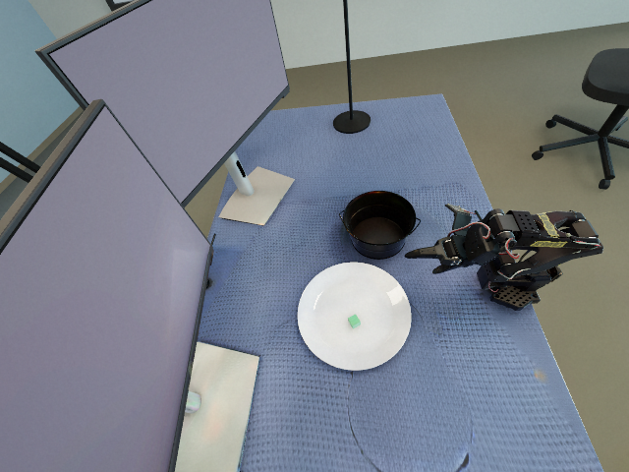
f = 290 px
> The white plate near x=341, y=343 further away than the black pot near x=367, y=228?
no
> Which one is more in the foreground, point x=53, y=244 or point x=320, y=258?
point x=53, y=244
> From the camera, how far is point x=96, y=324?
303 millimetres
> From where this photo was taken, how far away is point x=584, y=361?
1151 millimetres
